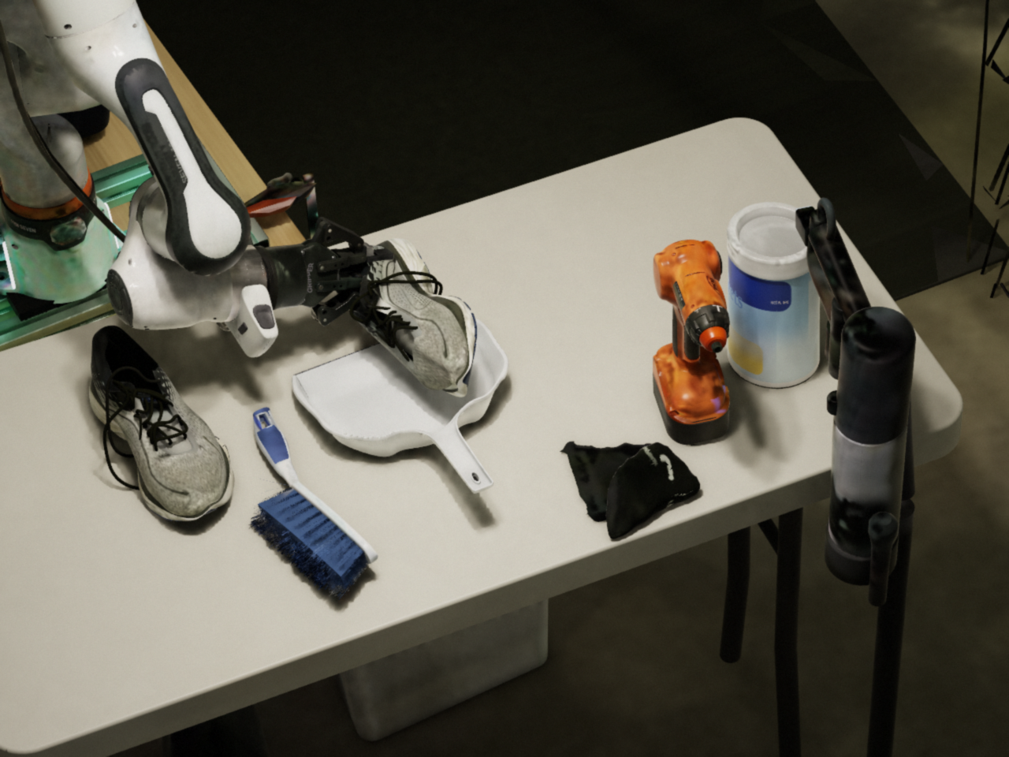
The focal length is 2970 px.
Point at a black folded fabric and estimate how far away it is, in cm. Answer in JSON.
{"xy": [651, 489], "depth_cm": 344.5}
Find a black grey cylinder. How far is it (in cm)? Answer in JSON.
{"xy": [862, 516], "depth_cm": 340.2}
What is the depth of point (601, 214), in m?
3.803
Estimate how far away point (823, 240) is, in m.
3.302
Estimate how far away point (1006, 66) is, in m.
5.263
